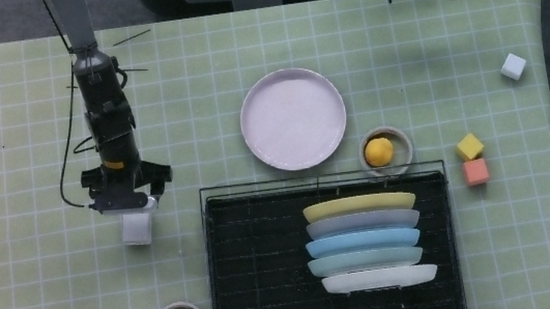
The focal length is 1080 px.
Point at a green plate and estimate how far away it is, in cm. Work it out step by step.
Position in the image: (319, 269)
Edge pixels: (309, 269), (421, 253)
Apparent size = √((421 - 309)² + (269 - 253)²) = 113 px
Physical size ≈ 17.6 cm
Depth = focal length × physical size / apparent size = 1080 × 17.6 / 113 = 168.2 cm
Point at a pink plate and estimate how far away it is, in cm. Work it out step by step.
Position in the image: (289, 135)
Edge pixels: (240, 119), (345, 119)
Apparent size = 345 - 240 = 105 px
Physical size ≈ 18.4 cm
Depth = focal length × physical size / apparent size = 1080 × 18.4 / 105 = 189.3 cm
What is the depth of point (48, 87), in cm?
192.2
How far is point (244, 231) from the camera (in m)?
1.825
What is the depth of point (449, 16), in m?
1.971
